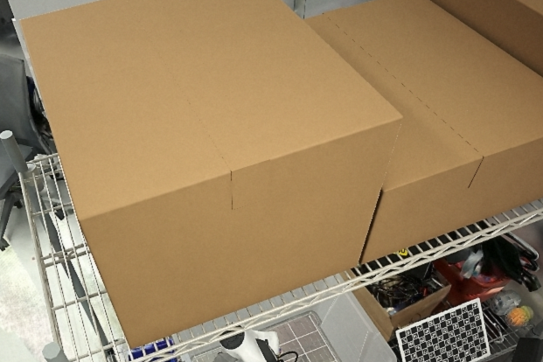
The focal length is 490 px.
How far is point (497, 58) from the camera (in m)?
0.86
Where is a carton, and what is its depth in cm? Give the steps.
Pixel: (236, 184)
Endpoints: (68, 187), (363, 78)
Span in the image = √((363 - 68)² + (187 - 78)²) = 314 px
Actual span ≈ 39.7 cm
Distance = focal length · actual span / span in the image = 490 · 39.7 / 314 = 62.0 cm
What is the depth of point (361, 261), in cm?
82.8
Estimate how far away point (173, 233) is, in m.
0.60
